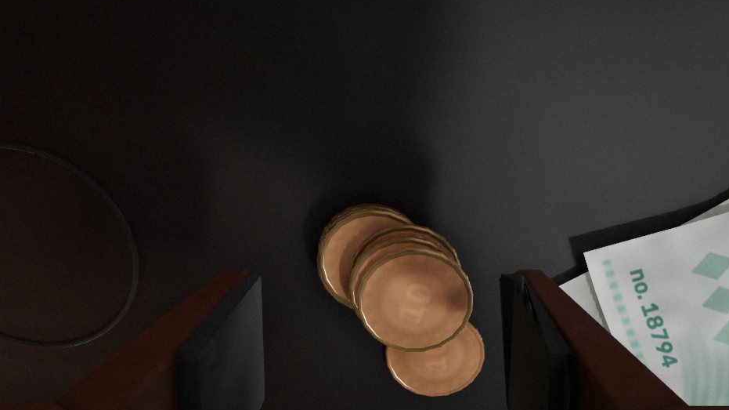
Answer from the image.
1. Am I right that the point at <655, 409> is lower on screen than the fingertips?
Yes.
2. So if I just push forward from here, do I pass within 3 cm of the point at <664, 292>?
No
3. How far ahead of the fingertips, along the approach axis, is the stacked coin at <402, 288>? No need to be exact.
It's 2 cm.
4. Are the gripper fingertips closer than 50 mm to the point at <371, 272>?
Yes
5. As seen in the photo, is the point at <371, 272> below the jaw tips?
No.
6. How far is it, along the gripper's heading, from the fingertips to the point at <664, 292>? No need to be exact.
Close to 3 cm.
